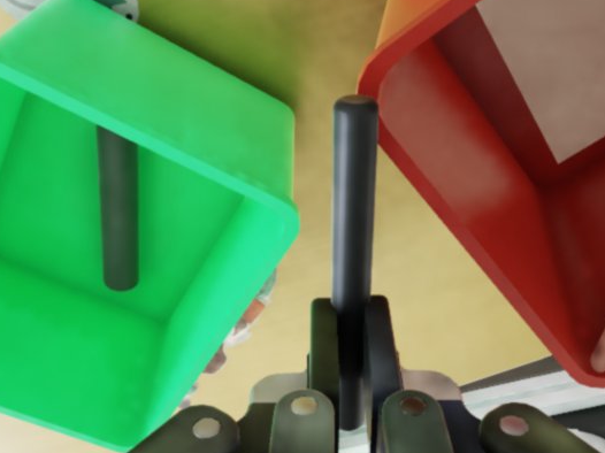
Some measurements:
Query: Tell me whether the jaws would still fall short of the dark grey marker near (122,170) once pushed 4.4 cm along their axis.
Result: yes
Query: Estimate the left/right move needed to align the gripper with the dark grey marker near (122,170). Report lengths in cm.
Result: 8.3 cm left
Query: Along the gripper's own up/down axis, how far is the dark grey marker near (122,170) from the gripper's pointing line (cm)?
Result: 0.4 cm up
